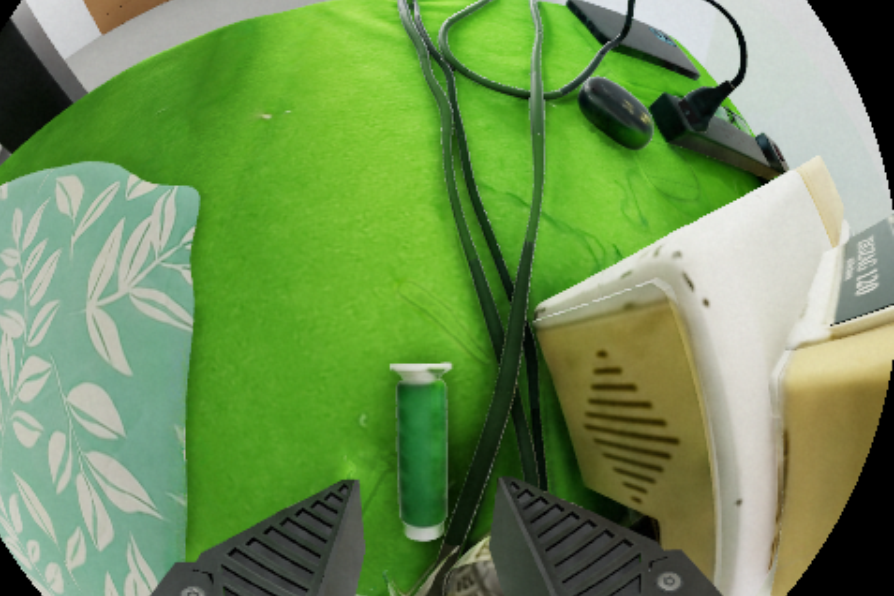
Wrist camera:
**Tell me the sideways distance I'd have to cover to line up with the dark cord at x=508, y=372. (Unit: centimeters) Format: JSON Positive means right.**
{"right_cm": 3.1}

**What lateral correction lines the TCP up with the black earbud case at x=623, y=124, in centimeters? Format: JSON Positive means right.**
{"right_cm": 12.0}

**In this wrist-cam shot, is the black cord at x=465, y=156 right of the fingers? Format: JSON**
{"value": true}

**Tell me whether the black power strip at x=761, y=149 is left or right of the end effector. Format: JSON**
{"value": "right"}

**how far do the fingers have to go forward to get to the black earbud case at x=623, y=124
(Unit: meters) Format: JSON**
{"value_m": 0.078}

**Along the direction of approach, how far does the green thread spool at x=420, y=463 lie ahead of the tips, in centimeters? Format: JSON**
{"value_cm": 2.3}

